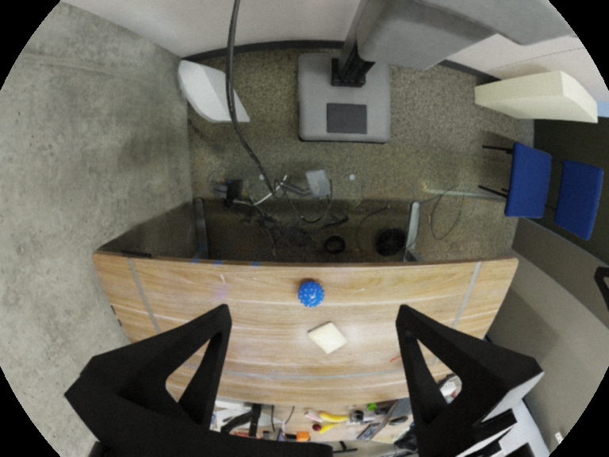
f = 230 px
Query: From where the camera sits, does the point at (181,108) lie nearer than the blue spiky ball at (310,293)? Yes or no?
Result: no
Query: What's the camera depth reading for the pale yellow sponge at (327,343)?
Result: 615 mm
Query: In this picture, how far from the camera is the laptop at (400,404)?
Result: 852 mm
Query: Range to the point at (422,32)?
Result: 222 mm
Query: Distance between the laptop at (400,404) and the blue spiky ball at (310,293) please
Result: 937 mm
